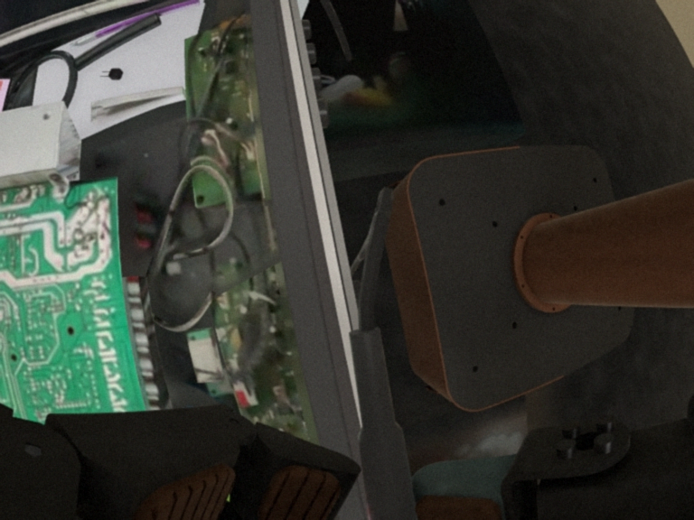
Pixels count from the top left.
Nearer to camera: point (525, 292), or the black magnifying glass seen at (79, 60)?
The black magnifying glass seen at (79, 60)

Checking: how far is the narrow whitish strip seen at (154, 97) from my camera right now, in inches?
7.6 inches

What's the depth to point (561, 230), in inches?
18.5 inches

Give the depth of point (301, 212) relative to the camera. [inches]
5.4 inches

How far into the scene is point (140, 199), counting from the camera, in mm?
204 millimeters

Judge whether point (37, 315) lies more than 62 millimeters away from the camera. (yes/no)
Yes

